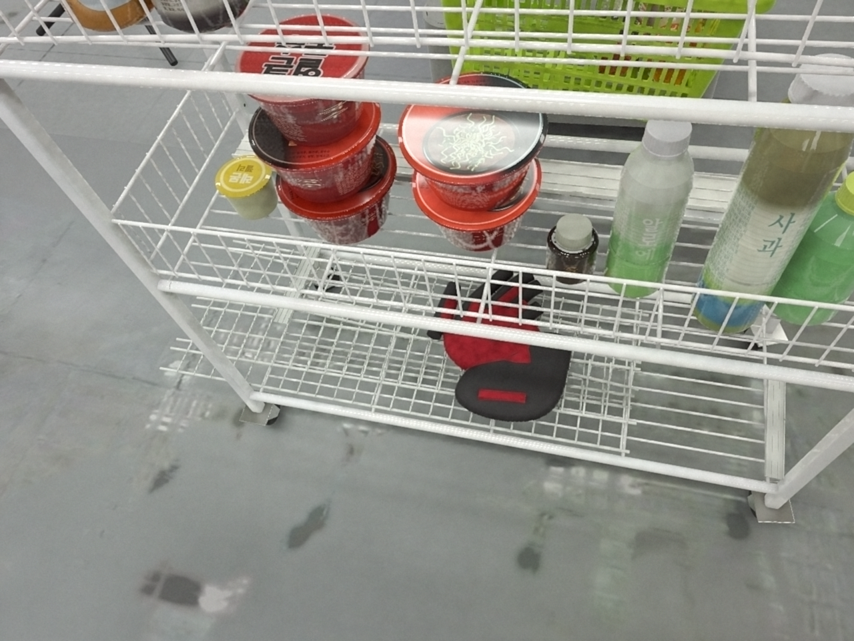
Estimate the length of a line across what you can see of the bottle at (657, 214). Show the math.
Actual size: about 5.2 cm
Opposite edges: (614, 207), (682, 219)
Size in the image = sqrt((682 - 614)^2 + (219 - 207)^2) = 69 px
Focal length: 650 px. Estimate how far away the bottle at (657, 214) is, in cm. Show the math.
Distance from the camera = focal length * actual size / size in the image = 650 * 5.2 / 69 = 49.0 cm
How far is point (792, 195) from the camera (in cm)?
41.6
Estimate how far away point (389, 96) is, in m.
0.38
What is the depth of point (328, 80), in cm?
38.7
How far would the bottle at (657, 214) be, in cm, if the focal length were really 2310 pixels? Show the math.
Distance from the camera = focal length * actual size / size in the image = 2310 * 5.2 / 69 = 174.1 cm
